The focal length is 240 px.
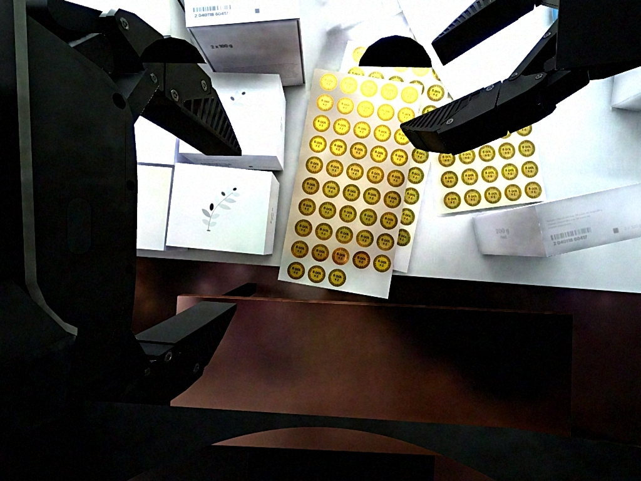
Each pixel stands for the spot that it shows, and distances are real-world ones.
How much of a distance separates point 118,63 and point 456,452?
0.137 m

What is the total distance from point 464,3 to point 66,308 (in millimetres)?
458

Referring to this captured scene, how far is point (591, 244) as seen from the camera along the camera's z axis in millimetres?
210

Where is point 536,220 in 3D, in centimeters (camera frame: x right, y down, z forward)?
(19.1, -1.7, 21.2)

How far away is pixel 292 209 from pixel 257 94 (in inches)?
4.98

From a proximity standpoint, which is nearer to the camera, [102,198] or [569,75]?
[102,198]

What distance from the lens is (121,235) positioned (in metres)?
0.068

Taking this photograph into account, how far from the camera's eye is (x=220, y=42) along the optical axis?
0.233 m

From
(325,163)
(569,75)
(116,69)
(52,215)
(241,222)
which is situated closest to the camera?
(52,215)

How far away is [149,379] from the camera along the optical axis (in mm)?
100

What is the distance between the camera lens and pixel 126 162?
6.8cm

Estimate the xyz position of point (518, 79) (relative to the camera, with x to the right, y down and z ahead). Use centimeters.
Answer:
(11.8, -9.6, 14.3)

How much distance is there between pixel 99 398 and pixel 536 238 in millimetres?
306

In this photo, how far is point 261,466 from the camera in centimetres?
73.1

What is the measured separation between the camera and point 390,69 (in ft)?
0.981

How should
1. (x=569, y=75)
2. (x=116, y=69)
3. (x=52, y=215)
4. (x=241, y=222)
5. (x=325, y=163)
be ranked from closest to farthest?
(x=52, y=215), (x=116, y=69), (x=569, y=75), (x=241, y=222), (x=325, y=163)

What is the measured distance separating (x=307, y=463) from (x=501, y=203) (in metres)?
0.883

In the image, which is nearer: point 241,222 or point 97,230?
point 97,230

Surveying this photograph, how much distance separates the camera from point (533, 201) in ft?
0.967

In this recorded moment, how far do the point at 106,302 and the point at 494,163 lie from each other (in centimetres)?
37.6

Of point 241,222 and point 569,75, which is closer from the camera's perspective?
point 569,75

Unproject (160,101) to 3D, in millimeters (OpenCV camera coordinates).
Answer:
(-70, -61, 105)

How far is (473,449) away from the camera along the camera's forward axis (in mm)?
13
